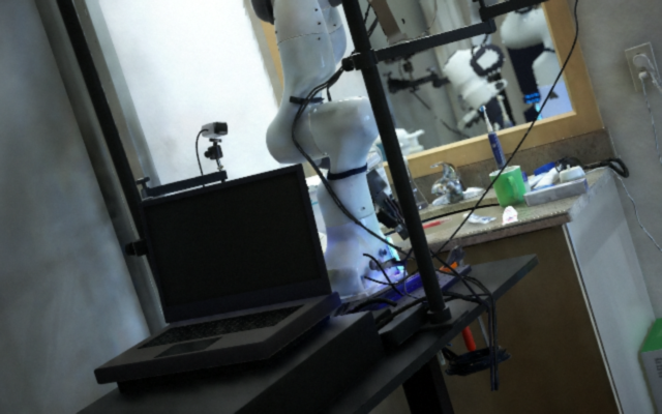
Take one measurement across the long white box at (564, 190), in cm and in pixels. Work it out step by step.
True size ≈ 15.1 cm
Edge pixels: (524, 200), (587, 185)
Size in the image = √((587 - 524)² + (200 - 185)²) = 65 px
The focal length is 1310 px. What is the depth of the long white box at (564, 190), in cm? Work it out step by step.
Depth = focal length · true size / size in the image = 1310 · 15.1 / 65 = 304.3 cm
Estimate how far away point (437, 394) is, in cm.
285.7
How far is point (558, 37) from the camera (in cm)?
337.8
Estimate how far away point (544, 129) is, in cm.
345.1
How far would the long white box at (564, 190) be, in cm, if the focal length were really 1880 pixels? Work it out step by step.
Depth = focal length · true size / size in the image = 1880 · 15.1 / 65 = 436.7 cm
